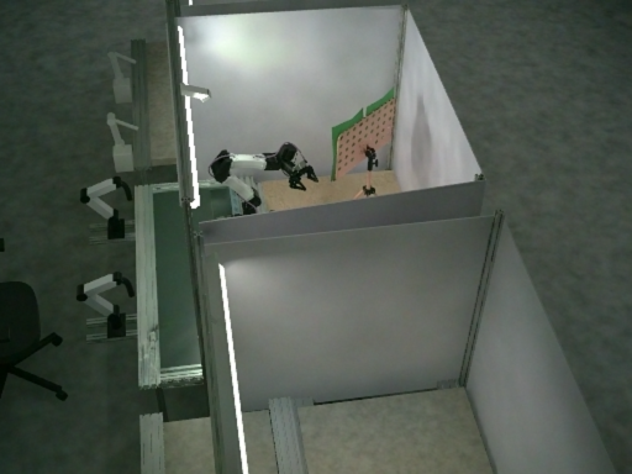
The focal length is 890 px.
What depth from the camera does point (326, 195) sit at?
4.534 m

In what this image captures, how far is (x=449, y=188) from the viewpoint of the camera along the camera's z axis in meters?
3.198

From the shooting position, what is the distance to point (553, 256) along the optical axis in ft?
17.443

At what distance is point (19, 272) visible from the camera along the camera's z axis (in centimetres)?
515.7

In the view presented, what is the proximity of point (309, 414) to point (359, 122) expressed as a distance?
125.4cm

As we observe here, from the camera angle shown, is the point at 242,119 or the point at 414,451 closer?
the point at 414,451

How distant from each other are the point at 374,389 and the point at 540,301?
3.608ft

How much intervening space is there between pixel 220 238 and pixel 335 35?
4.612 ft

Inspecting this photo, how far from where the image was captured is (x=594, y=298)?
508.4cm

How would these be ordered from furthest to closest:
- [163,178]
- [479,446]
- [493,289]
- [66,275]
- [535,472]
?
[163,178], [66,275], [479,446], [493,289], [535,472]

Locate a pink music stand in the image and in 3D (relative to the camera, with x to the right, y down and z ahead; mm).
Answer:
[365,145], at (224, -412, 3998)

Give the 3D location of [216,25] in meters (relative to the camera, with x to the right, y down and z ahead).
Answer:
(-0.445, -0.948, 3.996)

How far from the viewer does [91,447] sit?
4.343 m

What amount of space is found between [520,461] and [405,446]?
501 mm

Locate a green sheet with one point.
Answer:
(337, 130)

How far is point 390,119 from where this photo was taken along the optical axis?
4059 mm

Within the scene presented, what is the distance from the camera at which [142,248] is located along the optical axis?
167.37 inches

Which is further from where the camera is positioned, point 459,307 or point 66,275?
point 66,275

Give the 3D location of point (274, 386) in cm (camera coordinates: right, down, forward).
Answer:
(-16.7, 60.4, 359.8)
